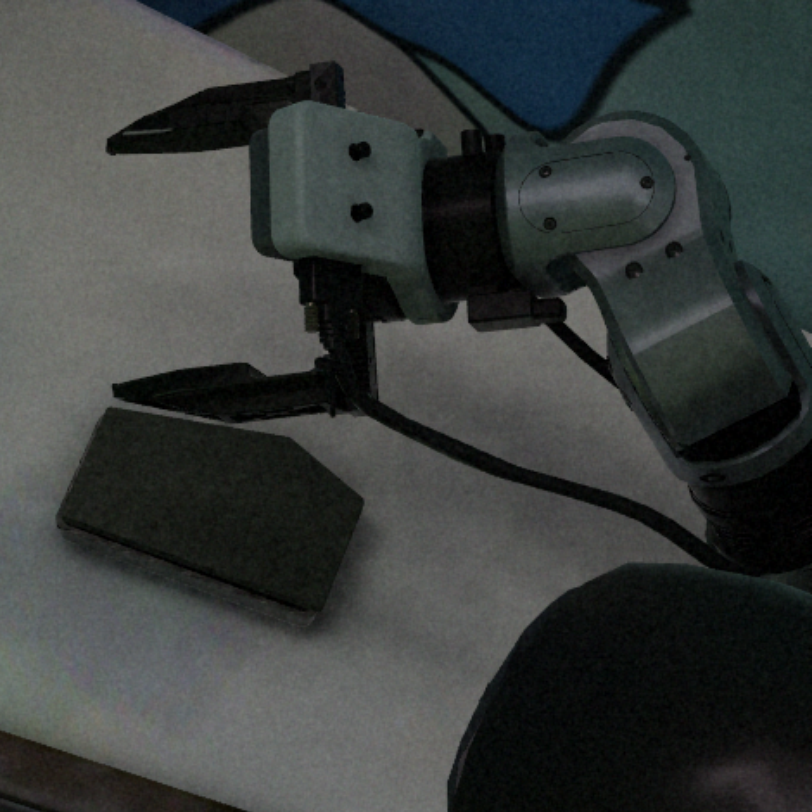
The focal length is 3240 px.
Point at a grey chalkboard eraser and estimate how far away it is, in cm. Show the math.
Position in the image: (171, 507)
Endpoints: (82, 454), (345, 551)
Apparent size = √((345 − 82)² + (551 − 454)²) = 280 px
Real size ≈ 10.9 cm
Depth = focal length × real size ÷ apparent size = 3240 × 10.9 ÷ 280 = 126.1 cm
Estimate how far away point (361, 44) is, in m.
1.41
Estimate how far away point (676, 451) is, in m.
1.06
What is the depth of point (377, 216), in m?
1.03
